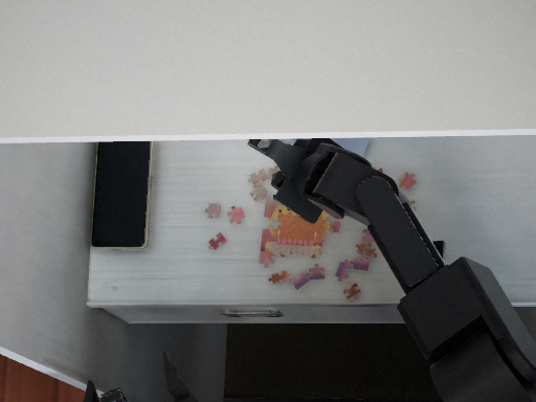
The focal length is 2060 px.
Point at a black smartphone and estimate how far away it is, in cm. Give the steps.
Position in the image: (113, 168)
Edge pixels: (94, 193), (151, 196)
Size in pixels = sqrt((151 - 94)^2 + (196 - 193)^2) = 57 px
Real size: about 8.0 cm
Depth = focal length * real size / size in pixels = 2060 * 8.0 / 57 = 289.1 cm
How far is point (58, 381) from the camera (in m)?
3.44
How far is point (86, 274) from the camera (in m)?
2.71
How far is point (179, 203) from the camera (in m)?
2.71
